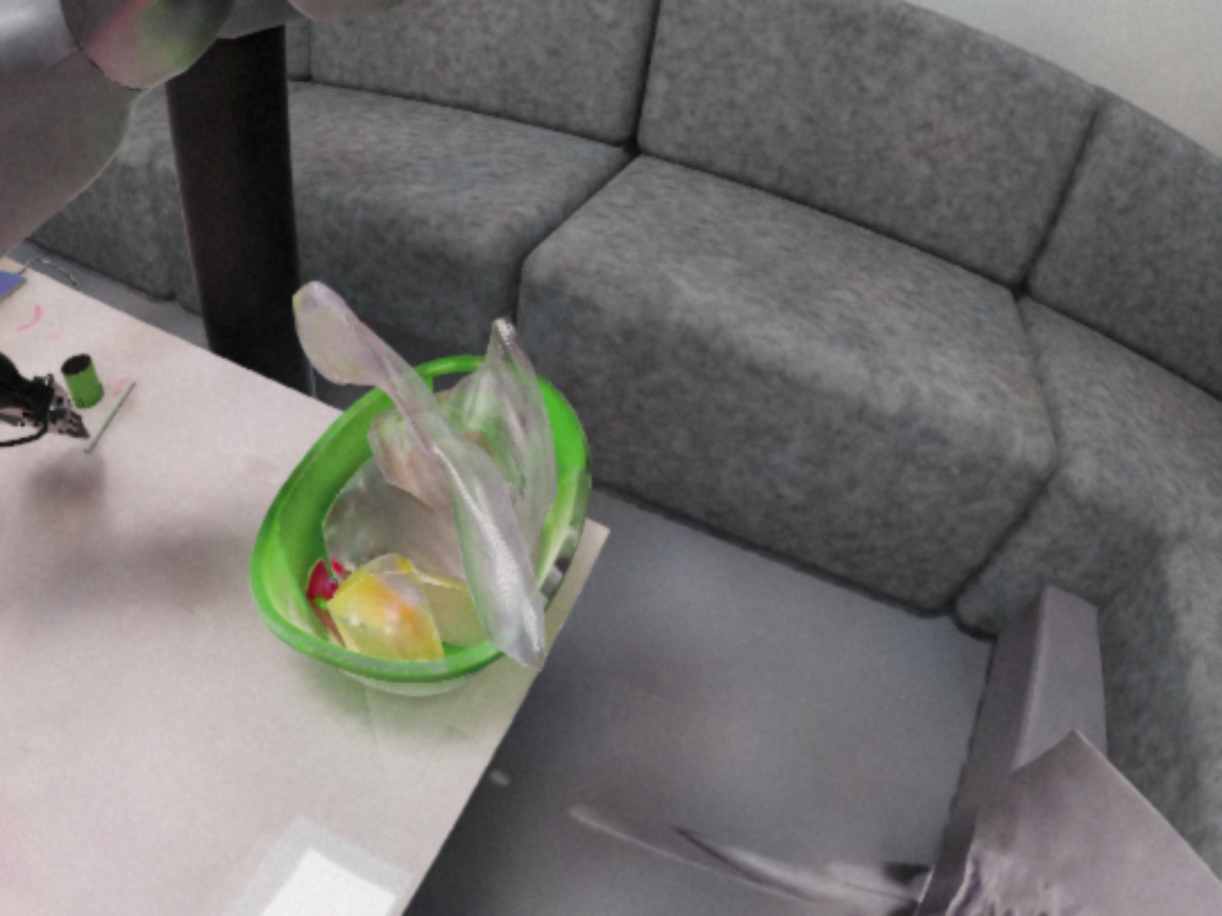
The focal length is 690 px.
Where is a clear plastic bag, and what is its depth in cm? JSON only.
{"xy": [495, 416], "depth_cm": 41.8}
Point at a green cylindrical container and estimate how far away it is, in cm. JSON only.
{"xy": [85, 372], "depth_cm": 57.8}
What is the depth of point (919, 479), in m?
0.899
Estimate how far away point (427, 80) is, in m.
1.444
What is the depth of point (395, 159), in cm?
120.9
